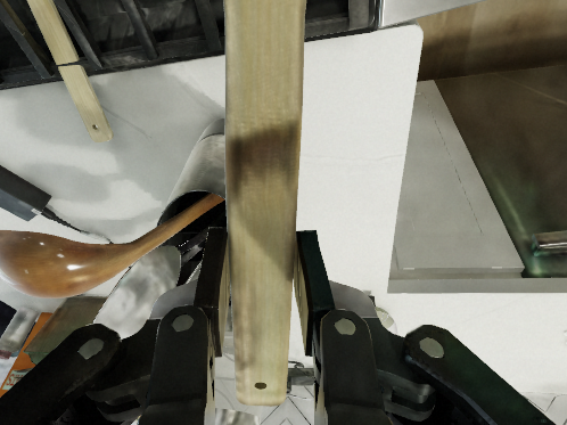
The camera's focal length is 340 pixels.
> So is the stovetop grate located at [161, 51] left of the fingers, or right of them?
left
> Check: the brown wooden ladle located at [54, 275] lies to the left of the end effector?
yes
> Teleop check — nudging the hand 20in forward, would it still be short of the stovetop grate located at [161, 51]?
no
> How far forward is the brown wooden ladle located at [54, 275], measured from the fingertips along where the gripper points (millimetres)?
79mm
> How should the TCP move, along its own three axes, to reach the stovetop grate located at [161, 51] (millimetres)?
left: 92mm, then up: 36mm, then forward: 233mm
